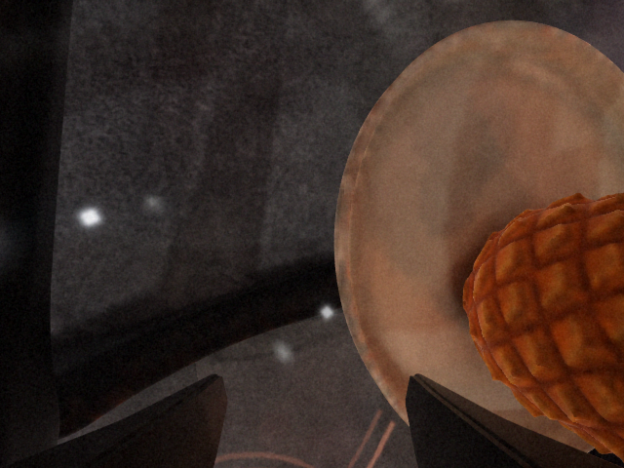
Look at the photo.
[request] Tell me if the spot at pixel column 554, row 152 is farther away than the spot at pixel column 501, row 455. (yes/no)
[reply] Yes
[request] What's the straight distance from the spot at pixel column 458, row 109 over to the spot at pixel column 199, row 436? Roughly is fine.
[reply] 16 centimeters
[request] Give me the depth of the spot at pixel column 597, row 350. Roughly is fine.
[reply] 11 centimeters
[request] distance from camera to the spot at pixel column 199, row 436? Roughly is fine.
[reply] 8 centimeters
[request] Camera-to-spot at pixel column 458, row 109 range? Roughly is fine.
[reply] 18 centimeters
